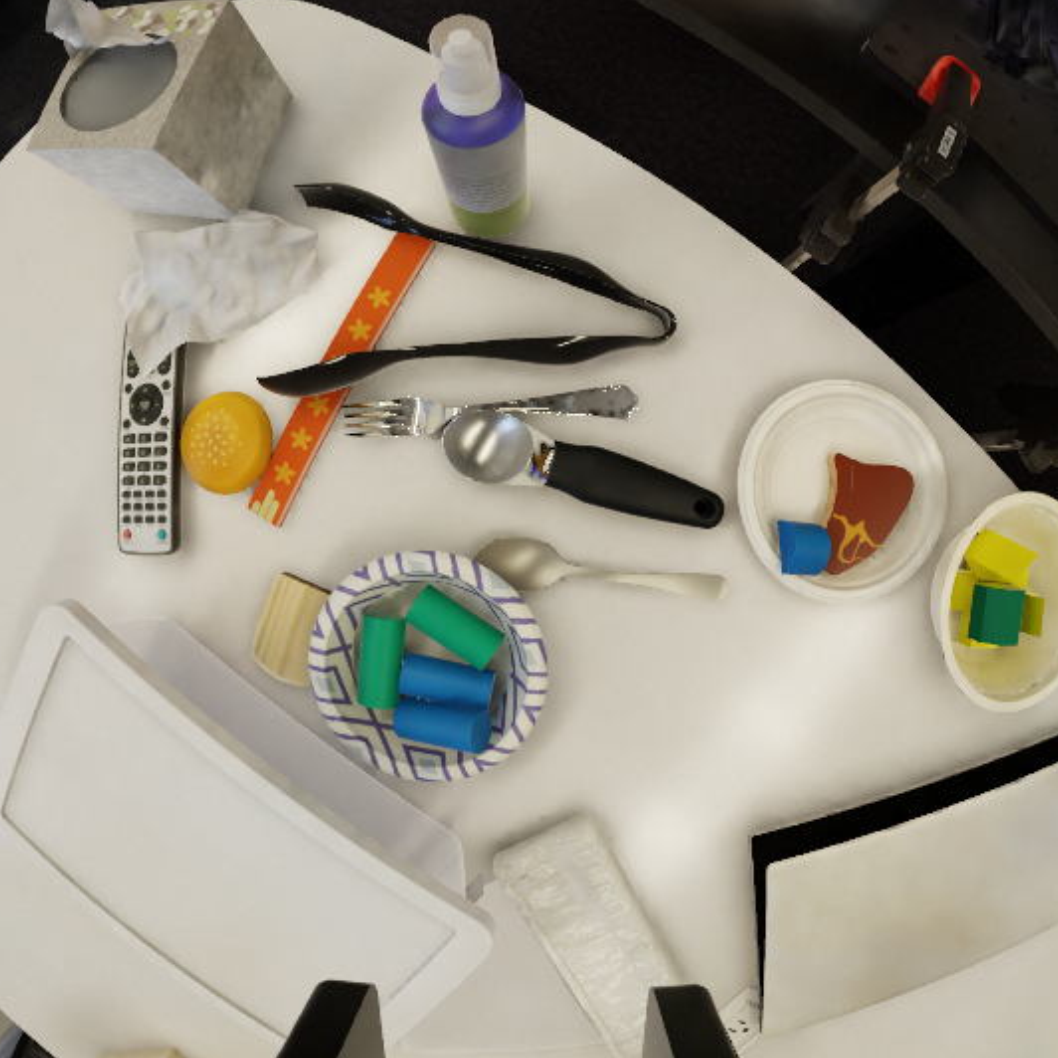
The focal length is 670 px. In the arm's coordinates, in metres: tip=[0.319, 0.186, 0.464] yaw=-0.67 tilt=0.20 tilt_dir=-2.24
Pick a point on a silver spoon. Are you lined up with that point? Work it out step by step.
Silver spoon: pixel (529, 571)
Where the gripper would land: (536, 590)
Offset right in the image ≈ -0.004 m
Offset up in the image ≈ 0.012 m
Image right, in the arm's axes = (cos(yaw), sin(yaw)) = (cos(-0.67), sin(-0.67)) = (0.784, -0.621)
Image up, in the arm's axes = (-sin(yaw), cos(yaw)) = (0.621, 0.784)
Move = offset right × image right + offset up × image up = -0.004 × (0.784, -0.621) + 0.012 × (0.621, 0.784) = (0.004, 0.012) m
New position = tip + move = (0.319, 0.186) + (0.004, 0.012) = (0.323, 0.198) m
Length of the move = √(0.004² + 0.012²) = 0.013 m
Lined up (within 0.02 m)? 0.013 < 0.02, so yes
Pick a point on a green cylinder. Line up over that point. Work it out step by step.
Green cylinder: pixel (442, 611)
Where the gripper would land: (536, 590)
Offset right in the image ≈ -0.057 m
Offset up in the image ≈ -0.010 m
Image right, in the arm's axes = (cos(yaw), sin(yaw)) = (cos(-0.67), sin(-0.67)) = (0.784, -0.621)
Image up, in the arm's axes = (-sin(yaw), cos(yaw)) = (0.621, 0.784)
Move = offset right × image right + offset up × image up = -0.057 × (0.784, -0.621) + (-0.010) × (0.621, 0.784) = (-0.051, 0.028) m
New position = tip + move = (0.319, 0.186) + (-0.051, 0.028) = (0.268, 0.214) m
Length of the move = √((-0.051)² + 0.028²) = 0.058 m
Lined up before the move (within 0.02 m)? 0.058 ≥ 0.02, so no
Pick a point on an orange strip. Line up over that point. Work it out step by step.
Orange strip: pixel (311, 418)
Where the gripper would land: (536, 590)
Offset right in the image ≈ -0.150 m
Offset up in the image ≈ 0.114 m
Image right, in the arm's axes = (cos(yaw), sin(yaw)) = (cos(-0.67), sin(-0.67)) = (0.784, -0.621)
Image up, in the arm's axes = (-sin(yaw), cos(yaw)) = (0.621, 0.784)
Move = offset right × image right + offset up × image up = -0.150 × (0.784, -0.621) + 0.114 × (0.621, 0.784) = (-0.047, 0.183) m
New position = tip + move = (0.319, 0.186) + (-0.047, 0.183) = (0.272, 0.369) m
Length of the move = √((-0.047)² + 0.183²) = 0.189 m
Lined up before the move (within 0.02 m)? 0.189 ≥ 0.02, so no
